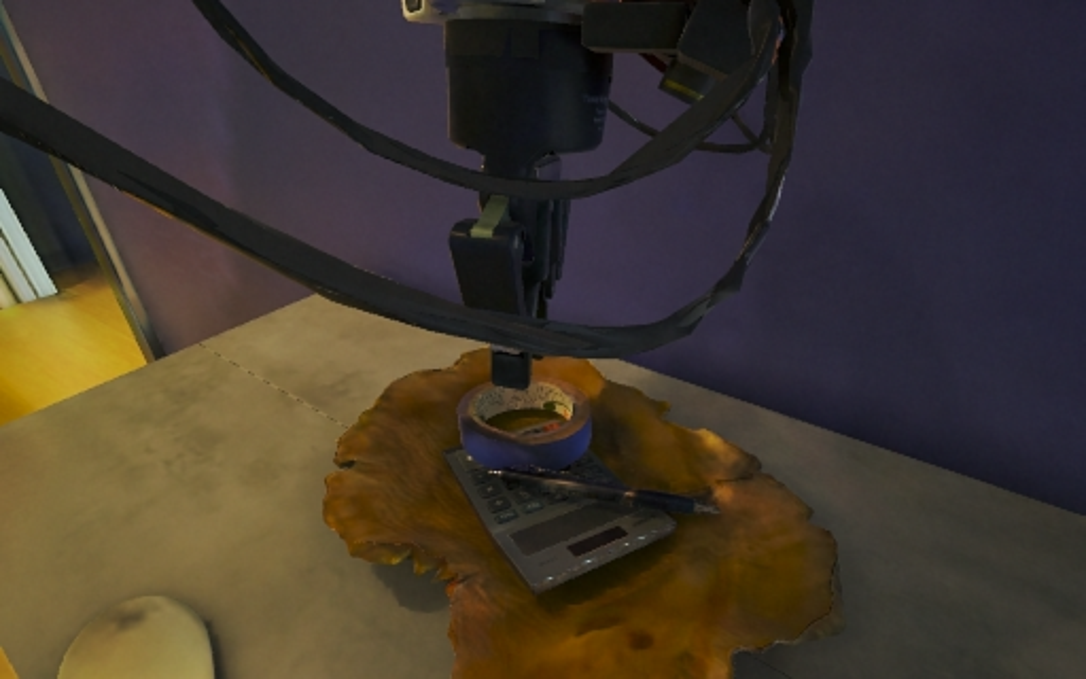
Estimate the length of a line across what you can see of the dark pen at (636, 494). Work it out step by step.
Actual size ≈ 14.5 cm
Edges: (487, 469), (721, 509)
Size in pixels = sqrt((721 - 487)^2 + (509 - 469)^2) = 237 px
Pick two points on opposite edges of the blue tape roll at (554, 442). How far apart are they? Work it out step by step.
Actual size ≈ 9.2 cm
Edges: (458, 423), (591, 423)
Size in pixels = 591 - 458 = 133 px
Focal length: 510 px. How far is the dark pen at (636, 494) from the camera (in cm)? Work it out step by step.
Distance from the camera = focal length * actual size / size in pixels = 510 * 14.5 / 237 = 31.2 cm
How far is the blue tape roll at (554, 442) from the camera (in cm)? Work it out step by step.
Distance from the camera = focal length * actual size / size in pixels = 510 * 9.2 / 133 = 35.3 cm
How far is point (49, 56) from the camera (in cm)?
90.2
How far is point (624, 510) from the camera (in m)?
0.316
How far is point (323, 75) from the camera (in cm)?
57.3
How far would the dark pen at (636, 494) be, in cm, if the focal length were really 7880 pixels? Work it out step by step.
Distance from the camera = focal length * actual size / size in pixels = 7880 * 14.5 / 237 = 482.1 cm
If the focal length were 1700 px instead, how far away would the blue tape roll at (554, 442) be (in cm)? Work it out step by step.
Distance from the camera = focal length * actual size / size in pixels = 1700 * 9.2 / 133 = 117.6 cm
